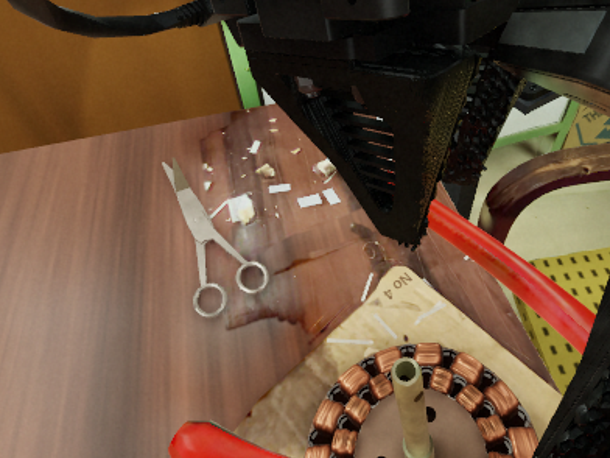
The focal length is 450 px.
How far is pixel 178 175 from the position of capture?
46.0 cm

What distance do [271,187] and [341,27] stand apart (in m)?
0.344

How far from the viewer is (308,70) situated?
0.377ft

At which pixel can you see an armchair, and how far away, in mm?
(522,193), 563 mm

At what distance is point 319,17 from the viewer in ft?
0.310

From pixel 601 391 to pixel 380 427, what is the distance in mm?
198

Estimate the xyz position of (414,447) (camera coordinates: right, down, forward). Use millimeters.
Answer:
(57, 110, 240)

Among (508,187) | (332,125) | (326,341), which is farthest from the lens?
(508,187)

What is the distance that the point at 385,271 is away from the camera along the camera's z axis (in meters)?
0.370

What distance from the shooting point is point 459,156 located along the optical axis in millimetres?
174

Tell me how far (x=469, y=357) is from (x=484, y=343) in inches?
1.76

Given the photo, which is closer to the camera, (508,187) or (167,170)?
(167,170)

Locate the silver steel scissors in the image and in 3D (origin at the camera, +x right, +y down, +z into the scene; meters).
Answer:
[193,211], at (-0.099, -0.019, 0.430)

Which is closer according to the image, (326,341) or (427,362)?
(427,362)

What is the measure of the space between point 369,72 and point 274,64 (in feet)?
0.114

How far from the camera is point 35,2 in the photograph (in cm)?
10.2

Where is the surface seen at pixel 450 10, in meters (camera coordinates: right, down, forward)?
(0.033, -0.050, 0.094)

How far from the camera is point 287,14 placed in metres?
0.101

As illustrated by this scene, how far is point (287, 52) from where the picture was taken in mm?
118
